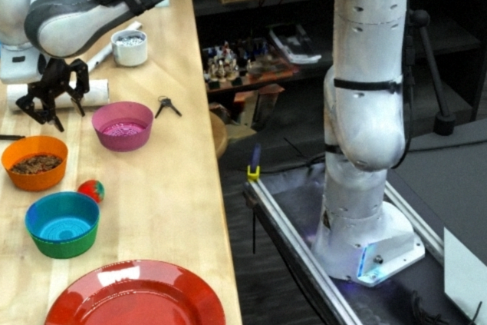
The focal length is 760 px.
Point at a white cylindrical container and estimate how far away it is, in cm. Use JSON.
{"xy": [129, 41], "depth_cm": 172.0}
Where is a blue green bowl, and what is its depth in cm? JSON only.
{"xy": [42, 222], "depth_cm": 126.6}
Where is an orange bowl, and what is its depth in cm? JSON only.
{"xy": [52, 144], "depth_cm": 141.5}
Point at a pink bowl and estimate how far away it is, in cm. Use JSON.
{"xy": [120, 133], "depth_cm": 149.6}
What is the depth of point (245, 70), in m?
2.800
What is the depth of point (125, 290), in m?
1.159
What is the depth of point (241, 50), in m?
2.923
